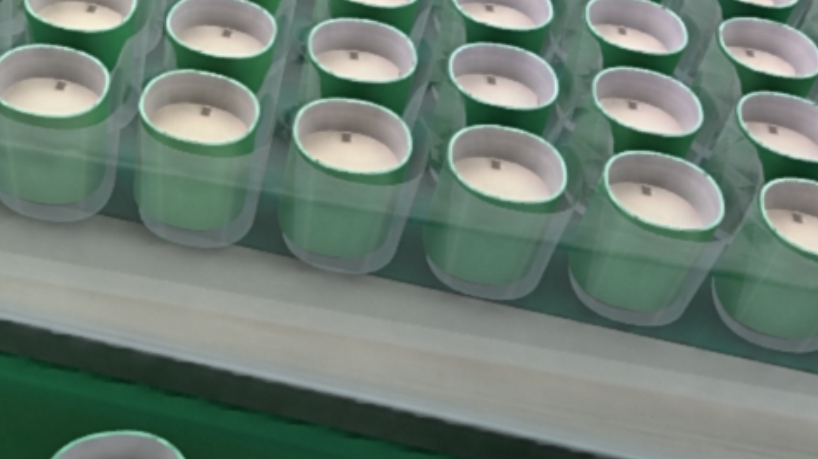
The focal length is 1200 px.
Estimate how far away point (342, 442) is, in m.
0.30
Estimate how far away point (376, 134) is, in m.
0.32
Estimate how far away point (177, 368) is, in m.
0.30
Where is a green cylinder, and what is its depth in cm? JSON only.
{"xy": [659, 193], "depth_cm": 31.9}
